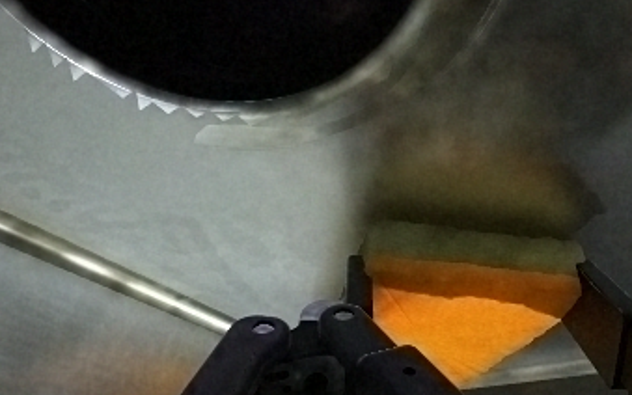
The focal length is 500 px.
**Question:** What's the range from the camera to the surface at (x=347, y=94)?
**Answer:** Roughly 11.7 cm.

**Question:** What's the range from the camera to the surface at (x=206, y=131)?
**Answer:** Roughly 13.0 cm.

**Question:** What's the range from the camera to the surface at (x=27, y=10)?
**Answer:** Roughly 10.7 cm.

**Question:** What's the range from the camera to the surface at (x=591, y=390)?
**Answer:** Roughly 23.8 cm.

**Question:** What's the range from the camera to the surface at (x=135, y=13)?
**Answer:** Roughly 11.9 cm.

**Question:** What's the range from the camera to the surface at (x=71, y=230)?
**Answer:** Roughly 16.4 cm.

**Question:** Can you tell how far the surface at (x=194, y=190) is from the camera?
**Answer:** It's 15.0 cm away.

